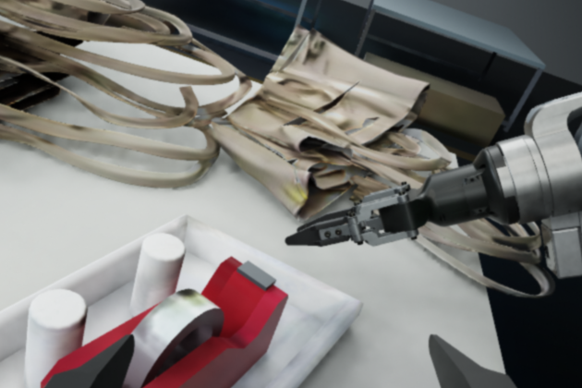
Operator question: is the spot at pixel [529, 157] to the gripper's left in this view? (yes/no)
No

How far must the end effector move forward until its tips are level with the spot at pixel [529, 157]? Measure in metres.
0.240 m

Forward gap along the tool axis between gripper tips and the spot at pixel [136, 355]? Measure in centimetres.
10.6 cm

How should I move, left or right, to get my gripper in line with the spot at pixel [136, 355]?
Left

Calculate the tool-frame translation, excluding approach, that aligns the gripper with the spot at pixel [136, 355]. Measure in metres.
0.090 m to the left, then 0.086 m down

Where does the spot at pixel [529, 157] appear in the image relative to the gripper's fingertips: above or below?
Above

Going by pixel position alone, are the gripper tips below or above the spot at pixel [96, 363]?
Above

